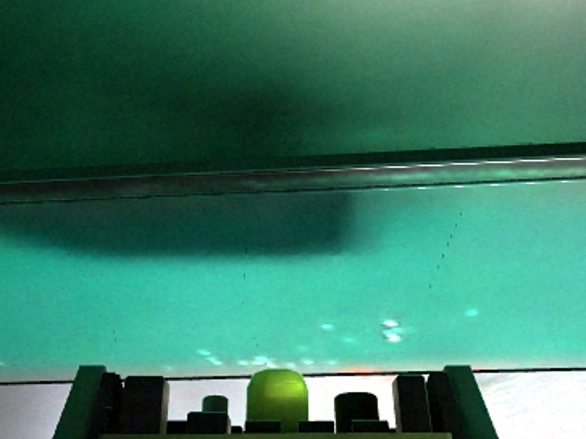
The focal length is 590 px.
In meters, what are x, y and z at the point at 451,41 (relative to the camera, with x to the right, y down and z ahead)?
(0.030, -0.034, 0.111)

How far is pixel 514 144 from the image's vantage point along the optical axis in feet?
0.430

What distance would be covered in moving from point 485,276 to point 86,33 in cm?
11.4

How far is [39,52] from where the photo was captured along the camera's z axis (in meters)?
0.110

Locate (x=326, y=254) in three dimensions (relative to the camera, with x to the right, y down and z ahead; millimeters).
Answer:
(8, 8, 150)

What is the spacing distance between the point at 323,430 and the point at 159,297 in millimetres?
75

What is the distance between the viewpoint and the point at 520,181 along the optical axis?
5.25 inches

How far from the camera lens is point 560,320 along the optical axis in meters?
0.174

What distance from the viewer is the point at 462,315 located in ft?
0.563

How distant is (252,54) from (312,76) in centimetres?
1.3

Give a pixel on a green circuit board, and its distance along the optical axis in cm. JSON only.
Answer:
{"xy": [283, 402], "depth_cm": 11.0}

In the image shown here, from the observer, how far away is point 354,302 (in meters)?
0.166

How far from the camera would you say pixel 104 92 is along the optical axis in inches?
4.63

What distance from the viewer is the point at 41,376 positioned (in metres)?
0.194

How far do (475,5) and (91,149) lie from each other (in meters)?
0.085
